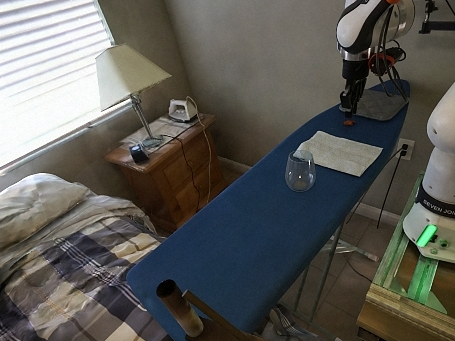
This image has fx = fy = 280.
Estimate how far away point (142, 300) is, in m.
0.667
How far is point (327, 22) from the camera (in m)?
1.306
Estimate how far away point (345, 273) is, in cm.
161.0
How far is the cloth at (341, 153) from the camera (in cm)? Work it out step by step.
True size ≈ 23.5 cm
Edges: (301, 143), (372, 162)
Apparent size = √((372 − 301)² + (162 − 143)²) = 73 px
Distance from the camera = focal length × true size ÷ apparent size = 280 × 23.5 ÷ 73 = 90.1 cm
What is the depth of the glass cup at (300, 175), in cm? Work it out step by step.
True size ≈ 12.1 cm
Edges: (300, 149), (300, 191)
Apparent size = 191 − 149 = 42 px
Distance from the camera = focal length × true size ÷ apparent size = 280 × 12.1 ÷ 42 = 80.7 cm
